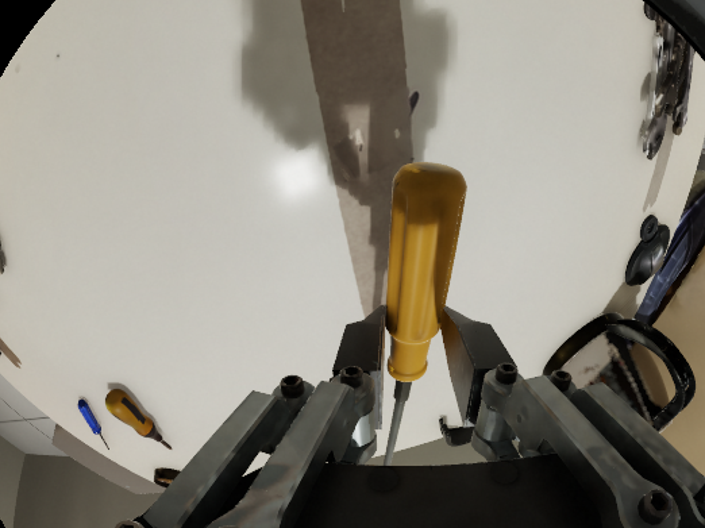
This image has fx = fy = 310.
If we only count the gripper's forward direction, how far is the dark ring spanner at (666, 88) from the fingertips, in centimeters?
Counting only the direction the gripper points, the dark ring spanner at (666, 88) is ahead of the jaw tips by 4.5 cm.
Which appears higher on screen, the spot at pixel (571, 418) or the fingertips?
In the image, the fingertips appear higher than the spot at pixel (571, 418).
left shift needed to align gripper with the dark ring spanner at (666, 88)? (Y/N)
N.
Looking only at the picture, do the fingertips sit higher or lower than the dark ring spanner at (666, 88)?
In the picture, the fingertips appear lower than the dark ring spanner at (666, 88).
